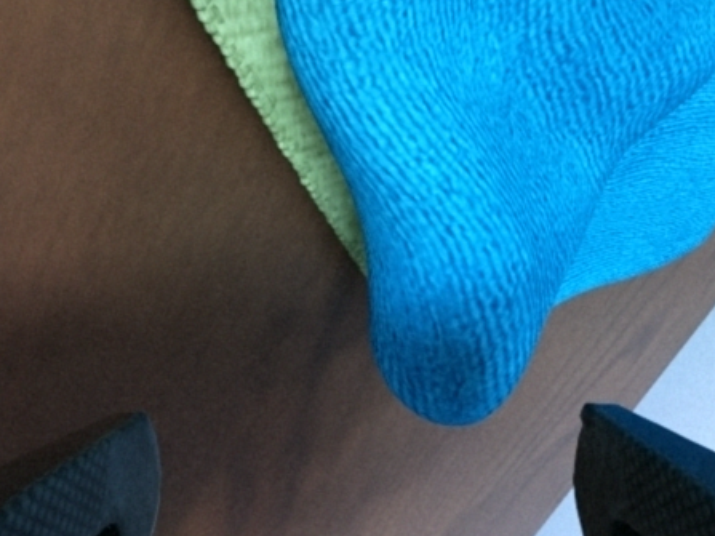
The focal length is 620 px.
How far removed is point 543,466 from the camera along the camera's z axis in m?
0.406

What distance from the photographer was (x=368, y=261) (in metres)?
0.133

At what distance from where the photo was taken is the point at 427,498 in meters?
0.327

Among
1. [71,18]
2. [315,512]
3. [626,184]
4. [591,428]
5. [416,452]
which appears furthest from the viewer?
[416,452]

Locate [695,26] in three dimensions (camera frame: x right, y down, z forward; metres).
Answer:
(0.065, -0.046, 0.113)

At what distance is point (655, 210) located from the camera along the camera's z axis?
19.6cm

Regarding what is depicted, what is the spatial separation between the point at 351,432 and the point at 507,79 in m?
0.165

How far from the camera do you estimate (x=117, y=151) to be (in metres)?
0.125

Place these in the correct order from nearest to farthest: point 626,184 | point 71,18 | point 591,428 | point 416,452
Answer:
point 591,428
point 71,18
point 626,184
point 416,452

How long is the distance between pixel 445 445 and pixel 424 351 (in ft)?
0.627

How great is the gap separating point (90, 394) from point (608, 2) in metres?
0.148

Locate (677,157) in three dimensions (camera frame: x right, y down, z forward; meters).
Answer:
(0.101, -0.035, 0.189)

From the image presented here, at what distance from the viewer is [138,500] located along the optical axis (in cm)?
8.1

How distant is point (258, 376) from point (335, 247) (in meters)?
0.048

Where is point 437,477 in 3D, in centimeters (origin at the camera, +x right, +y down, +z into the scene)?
(4.1, 10.5, 31.8)

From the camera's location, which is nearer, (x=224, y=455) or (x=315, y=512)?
(x=224, y=455)

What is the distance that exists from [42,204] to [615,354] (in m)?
0.325

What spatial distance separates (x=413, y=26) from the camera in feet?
0.351

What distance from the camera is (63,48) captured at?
0.108m

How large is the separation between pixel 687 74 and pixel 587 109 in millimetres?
20

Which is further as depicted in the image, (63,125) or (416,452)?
(416,452)

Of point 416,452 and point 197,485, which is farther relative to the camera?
point 416,452

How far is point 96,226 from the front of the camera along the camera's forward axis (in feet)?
0.435
